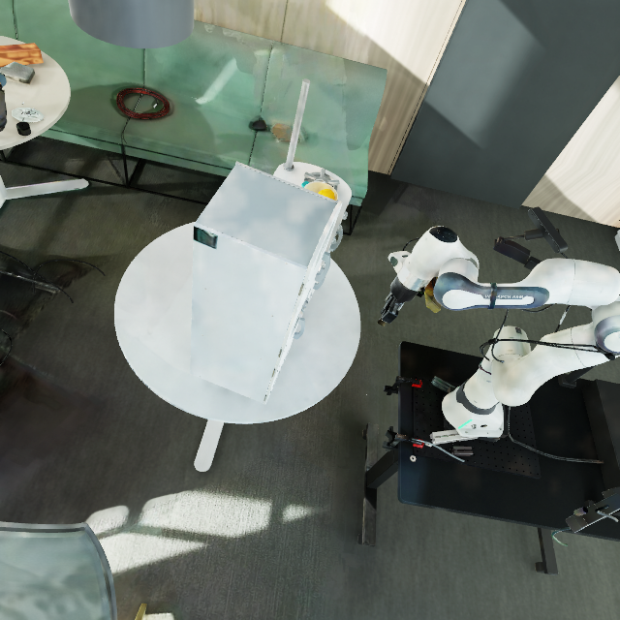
The white furniture at pixel (239, 337) is at a depth of 145cm.
Measured from the camera, the point at (233, 340) is 147cm away.
From the camera's viewpoint, the farther of the point at (382, 319) and the point at (613, 444) is the point at (613, 444).
The estimated depth of the point at (584, 278) from the camera is 114cm.
The z-distance from the camera to the point at (220, 333) is 146cm.
The depth at the point at (239, 275) is 122cm.
Seen from the camera, the point at (565, 356) lies at a depth of 130cm.
